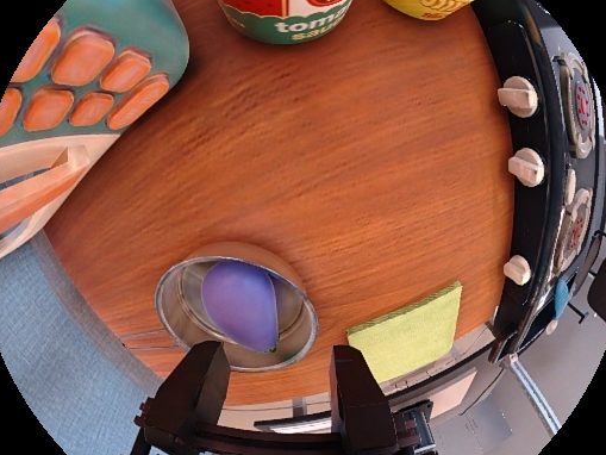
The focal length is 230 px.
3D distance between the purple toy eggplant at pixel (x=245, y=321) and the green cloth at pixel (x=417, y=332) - 15 cm
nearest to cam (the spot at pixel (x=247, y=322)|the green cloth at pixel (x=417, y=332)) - the spot at pixel (x=247, y=322)
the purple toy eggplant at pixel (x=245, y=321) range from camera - 10 cm
